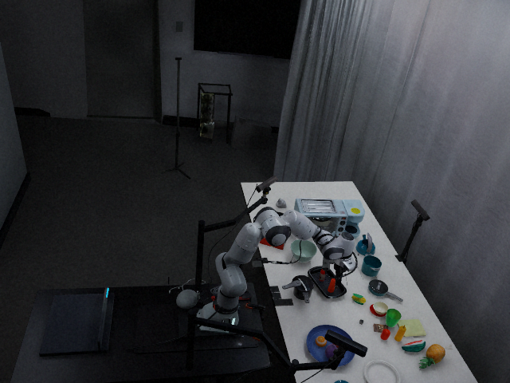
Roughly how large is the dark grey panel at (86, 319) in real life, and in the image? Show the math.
Physical size ≈ 31.1 cm
Edge pixels: (47, 322), (111, 318)
Size in pixels = √((111 - 47)² + (322 - 318)²) = 64 px
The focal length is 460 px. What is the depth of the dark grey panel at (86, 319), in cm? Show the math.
Depth = focal length · physical size / size in pixels = 460 · 31.1 / 64 = 223.5 cm
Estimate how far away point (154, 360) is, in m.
2.256
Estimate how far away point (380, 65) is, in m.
3.503
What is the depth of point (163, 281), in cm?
368.0
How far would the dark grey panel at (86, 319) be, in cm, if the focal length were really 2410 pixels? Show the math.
Depth = focal length · physical size / size in pixels = 2410 · 31.1 / 64 = 1171.1 cm
